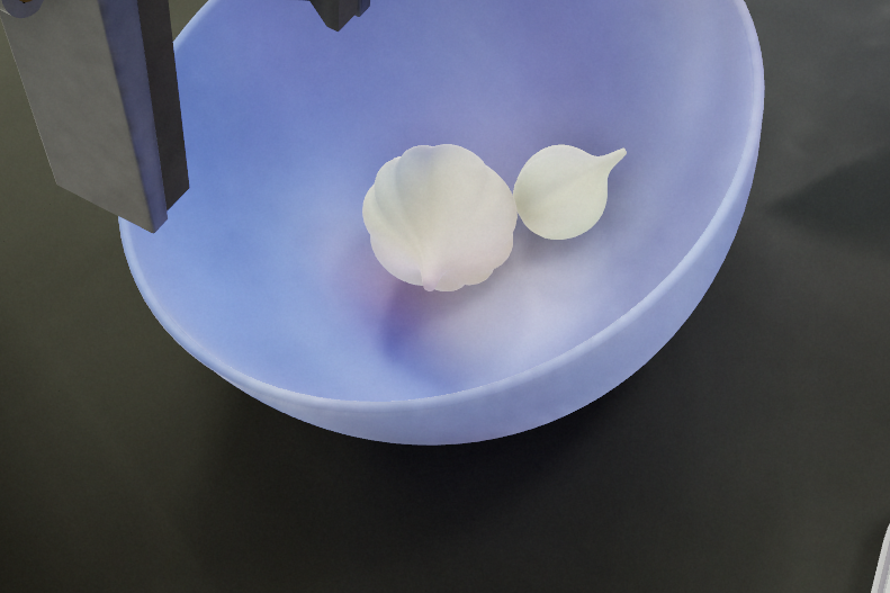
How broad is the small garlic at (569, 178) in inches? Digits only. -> 0.9
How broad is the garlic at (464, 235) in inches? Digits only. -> 1.5
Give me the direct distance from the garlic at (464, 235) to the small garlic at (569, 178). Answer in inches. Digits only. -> 1.3
